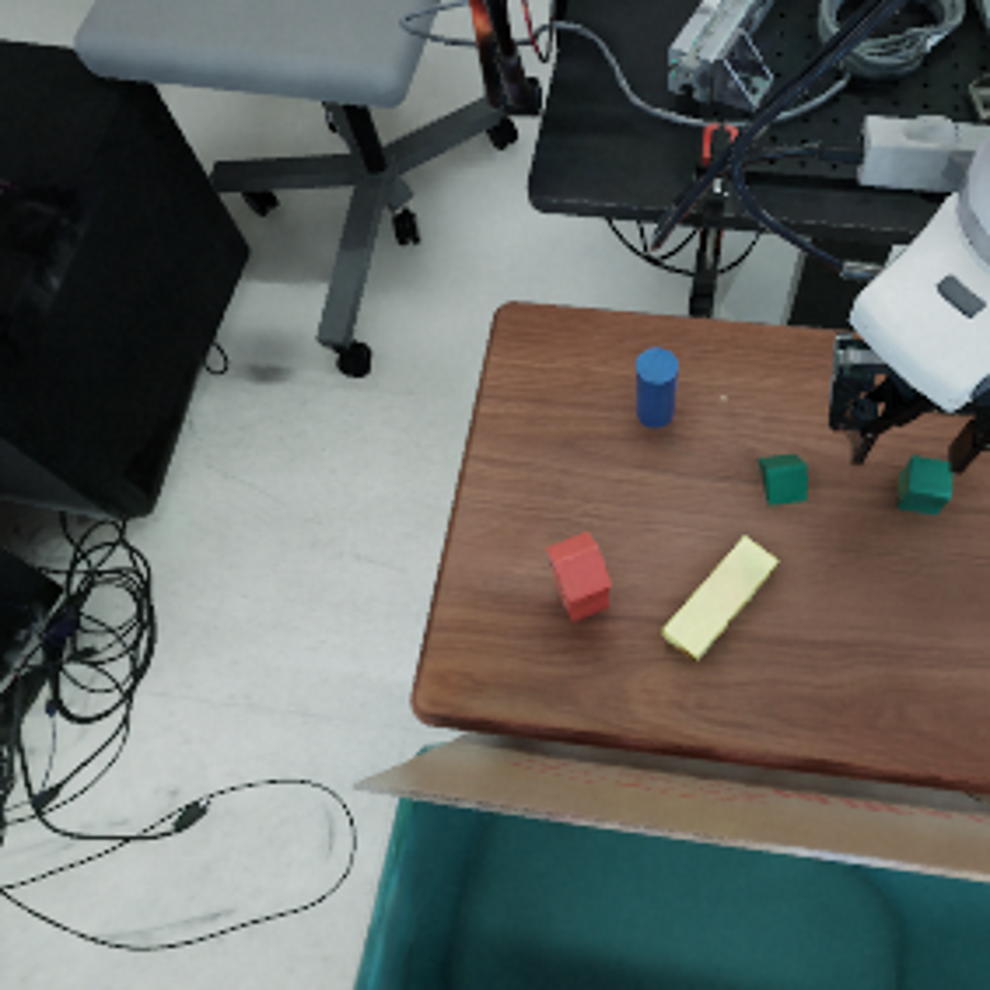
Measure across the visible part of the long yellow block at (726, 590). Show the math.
Physical size ≈ 9.0 cm
Opposite edges: (679, 646), (761, 549)
Size in the image = sqrt((761 - 679)^2 + (646 - 549)^2) = 127 px
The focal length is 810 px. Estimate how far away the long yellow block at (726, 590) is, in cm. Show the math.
Distance = focal length * physical size / size in the image = 810 * 9.0 / 127 = 57.4 cm
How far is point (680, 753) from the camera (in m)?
0.534
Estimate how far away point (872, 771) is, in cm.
52.3
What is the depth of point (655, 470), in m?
0.603
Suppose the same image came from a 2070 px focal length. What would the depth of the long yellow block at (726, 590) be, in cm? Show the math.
Distance = focal length * physical size / size in the image = 2070 * 9.0 / 127 = 146.7 cm
